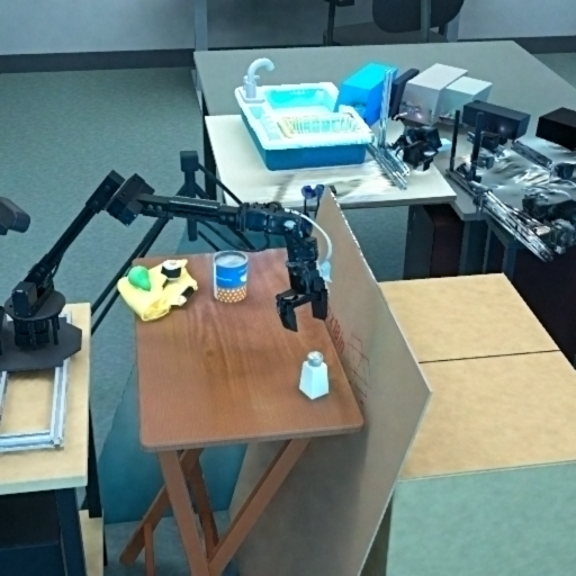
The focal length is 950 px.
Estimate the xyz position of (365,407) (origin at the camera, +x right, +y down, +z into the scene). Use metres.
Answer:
(0.124, 0.192, 1.526)

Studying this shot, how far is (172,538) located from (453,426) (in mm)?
971

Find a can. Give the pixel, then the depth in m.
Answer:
(225, 281), 1.776 m

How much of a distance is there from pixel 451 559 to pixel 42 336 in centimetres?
77.6

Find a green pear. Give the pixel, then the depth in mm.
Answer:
(137, 279), 1787 mm

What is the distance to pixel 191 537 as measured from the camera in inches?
64.06

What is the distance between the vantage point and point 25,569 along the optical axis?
5.142 feet

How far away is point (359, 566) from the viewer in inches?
57.32

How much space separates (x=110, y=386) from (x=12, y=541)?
1.182 m

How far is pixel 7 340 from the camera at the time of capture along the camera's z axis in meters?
1.672

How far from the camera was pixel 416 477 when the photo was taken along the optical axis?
1387 millimetres

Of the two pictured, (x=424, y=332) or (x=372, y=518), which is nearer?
(x=372, y=518)

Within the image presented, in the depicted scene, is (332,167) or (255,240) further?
(332,167)

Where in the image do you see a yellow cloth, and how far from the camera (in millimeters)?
[149,303], 1741 millimeters

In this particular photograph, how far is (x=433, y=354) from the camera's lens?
5.439 ft

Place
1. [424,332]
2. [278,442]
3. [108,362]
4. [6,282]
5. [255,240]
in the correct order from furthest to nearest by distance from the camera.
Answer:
[6,282], [108,362], [255,240], [278,442], [424,332]

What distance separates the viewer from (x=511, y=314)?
5.830 ft

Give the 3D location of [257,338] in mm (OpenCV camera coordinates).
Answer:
(-55, 89, 1697)

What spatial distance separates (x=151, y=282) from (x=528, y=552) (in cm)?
83.5

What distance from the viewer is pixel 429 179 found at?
7.382 feet
